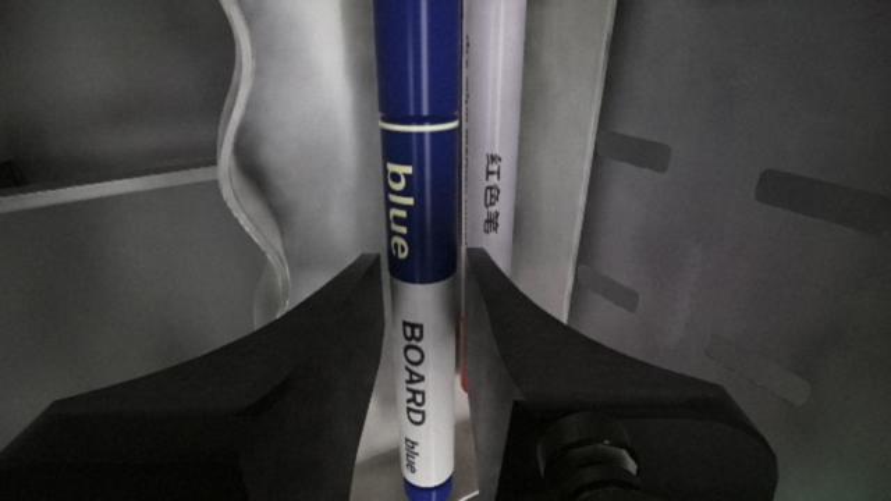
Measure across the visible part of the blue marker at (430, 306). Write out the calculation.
Real span ≈ 1.5 cm
Opposite edges: (391, 306), (455, 306)
Span in pixels = 455 - 391 = 64 px
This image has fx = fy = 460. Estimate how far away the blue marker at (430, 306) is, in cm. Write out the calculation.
Distance = focal length * real span / span in pixels = 460 * 1.5 / 64 = 10.8 cm
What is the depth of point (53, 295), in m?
0.598
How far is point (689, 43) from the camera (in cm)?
9.7
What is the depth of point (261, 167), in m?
0.110
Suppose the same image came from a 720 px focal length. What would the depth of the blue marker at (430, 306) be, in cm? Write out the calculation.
Distance = focal length * real span / span in pixels = 720 * 1.5 / 64 = 16.9 cm
